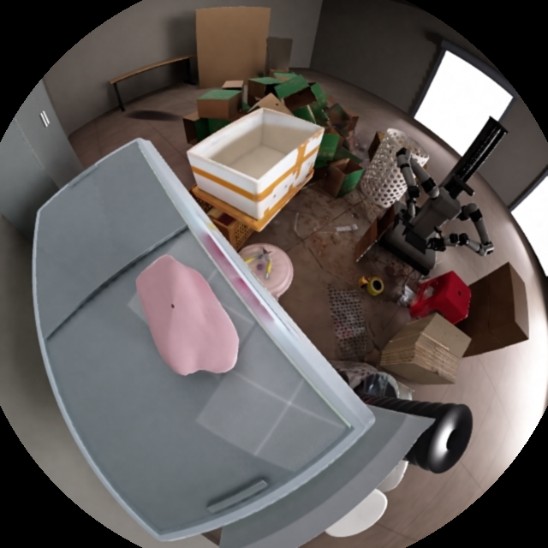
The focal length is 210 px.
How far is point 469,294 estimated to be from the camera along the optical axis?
970 millimetres

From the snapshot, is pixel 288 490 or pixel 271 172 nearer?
pixel 288 490

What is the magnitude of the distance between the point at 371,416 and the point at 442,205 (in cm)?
125.9

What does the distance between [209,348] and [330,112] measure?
246.4 centimetres

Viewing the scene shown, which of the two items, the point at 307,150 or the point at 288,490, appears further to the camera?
the point at 307,150

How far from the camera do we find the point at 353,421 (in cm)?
33.7

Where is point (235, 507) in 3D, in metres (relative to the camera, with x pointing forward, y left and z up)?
(0.251, 0.086, -0.524)

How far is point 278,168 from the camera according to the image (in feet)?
2.578

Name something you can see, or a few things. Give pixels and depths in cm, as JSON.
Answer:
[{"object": "low red plastic stool", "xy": [451, 299], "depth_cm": 93.9}, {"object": "pink bag", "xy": [182, 314], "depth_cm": 31.6}, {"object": "large blue-grey container", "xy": [198, 225], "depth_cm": 49.7}, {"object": "yellow tape dispenser", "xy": [375, 280], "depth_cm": 127.3}, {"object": "white foam box", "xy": [241, 178], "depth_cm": 75.6}]

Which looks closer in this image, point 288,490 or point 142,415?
point 288,490

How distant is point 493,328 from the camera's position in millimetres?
735

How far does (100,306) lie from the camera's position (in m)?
0.402

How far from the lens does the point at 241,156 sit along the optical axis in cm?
115.9

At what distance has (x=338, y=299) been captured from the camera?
4.092 ft

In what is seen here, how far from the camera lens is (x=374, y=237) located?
1.099m

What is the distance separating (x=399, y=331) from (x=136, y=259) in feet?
4.740

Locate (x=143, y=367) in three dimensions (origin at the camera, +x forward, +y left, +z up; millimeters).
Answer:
(362, 284, -204)

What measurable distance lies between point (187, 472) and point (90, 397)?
0.957 feet
